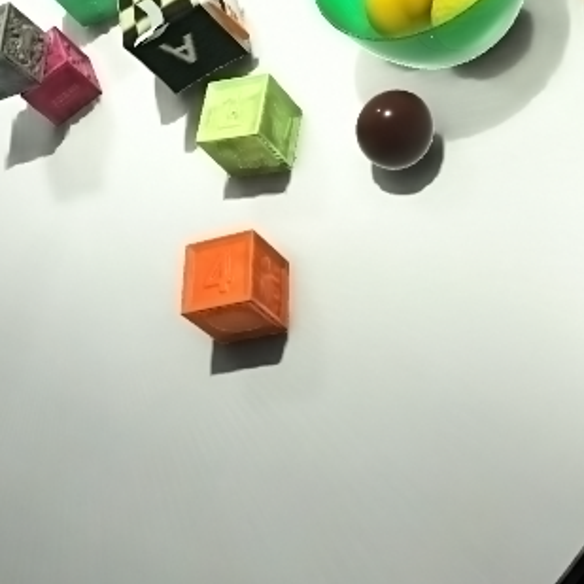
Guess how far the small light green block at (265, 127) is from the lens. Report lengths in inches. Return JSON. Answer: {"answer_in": 30}
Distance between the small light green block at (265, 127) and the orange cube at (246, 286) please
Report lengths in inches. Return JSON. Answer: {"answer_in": 5}
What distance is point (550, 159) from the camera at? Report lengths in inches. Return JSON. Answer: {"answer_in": 27}
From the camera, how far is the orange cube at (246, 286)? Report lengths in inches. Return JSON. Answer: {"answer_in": 27}
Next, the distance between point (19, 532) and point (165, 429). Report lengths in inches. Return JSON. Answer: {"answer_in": 5}
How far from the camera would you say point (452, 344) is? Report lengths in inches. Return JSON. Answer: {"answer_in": 26}
